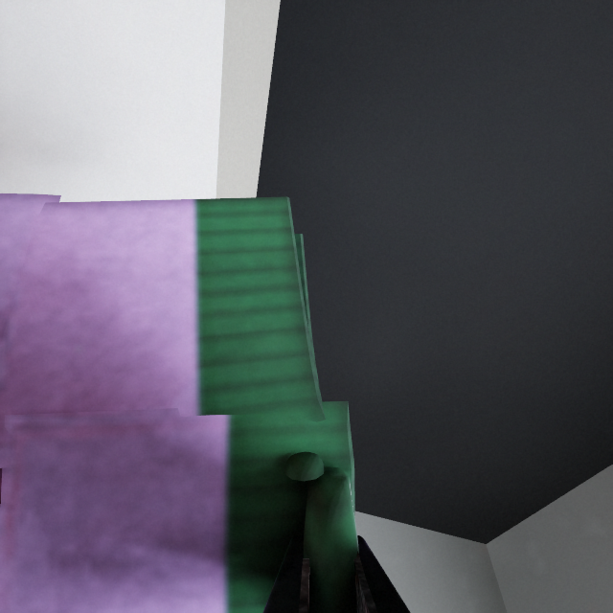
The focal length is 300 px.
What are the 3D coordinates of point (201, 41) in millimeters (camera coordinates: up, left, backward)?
(261, 103, -291)

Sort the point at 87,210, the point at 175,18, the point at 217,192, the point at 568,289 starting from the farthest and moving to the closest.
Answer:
the point at 568,289
the point at 217,192
the point at 175,18
the point at 87,210

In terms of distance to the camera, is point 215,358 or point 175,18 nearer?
point 215,358

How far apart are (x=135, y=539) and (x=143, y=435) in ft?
0.082

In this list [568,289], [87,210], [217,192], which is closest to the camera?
[87,210]

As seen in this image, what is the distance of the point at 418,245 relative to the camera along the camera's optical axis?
3.441 feet

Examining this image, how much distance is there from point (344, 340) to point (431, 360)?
1.311 ft

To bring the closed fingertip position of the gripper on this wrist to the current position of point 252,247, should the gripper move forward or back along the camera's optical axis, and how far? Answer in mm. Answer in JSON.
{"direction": "forward", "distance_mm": 20}

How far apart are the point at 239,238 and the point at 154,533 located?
8.3 cm

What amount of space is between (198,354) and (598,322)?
5.036 ft

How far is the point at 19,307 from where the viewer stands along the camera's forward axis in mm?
81

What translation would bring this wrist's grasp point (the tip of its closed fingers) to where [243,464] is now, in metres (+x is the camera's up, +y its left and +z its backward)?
(0.023, 0.022, 0.000)

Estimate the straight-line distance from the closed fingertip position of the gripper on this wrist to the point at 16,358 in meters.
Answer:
0.095

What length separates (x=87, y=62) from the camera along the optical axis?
1.027 ft

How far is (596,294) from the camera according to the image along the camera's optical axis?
3.480 ft

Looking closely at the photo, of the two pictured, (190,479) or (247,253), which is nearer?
(190,479)

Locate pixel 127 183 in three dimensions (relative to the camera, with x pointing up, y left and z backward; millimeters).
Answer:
(158, 229, -379)

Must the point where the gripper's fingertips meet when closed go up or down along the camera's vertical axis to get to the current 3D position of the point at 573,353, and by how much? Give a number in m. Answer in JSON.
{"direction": "down", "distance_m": 0.129}

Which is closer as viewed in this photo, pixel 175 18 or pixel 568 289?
pixel 175 18

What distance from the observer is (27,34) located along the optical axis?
1.005 ft

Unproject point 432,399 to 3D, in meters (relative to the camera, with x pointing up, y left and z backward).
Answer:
(-0.459, -0.619, -1.454)

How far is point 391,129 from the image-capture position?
2.862ft

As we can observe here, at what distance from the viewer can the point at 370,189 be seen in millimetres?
968

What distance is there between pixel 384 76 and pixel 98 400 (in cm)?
101.7

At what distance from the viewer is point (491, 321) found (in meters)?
1.175

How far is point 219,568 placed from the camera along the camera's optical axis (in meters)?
0.075

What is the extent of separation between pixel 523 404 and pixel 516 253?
0.804 m
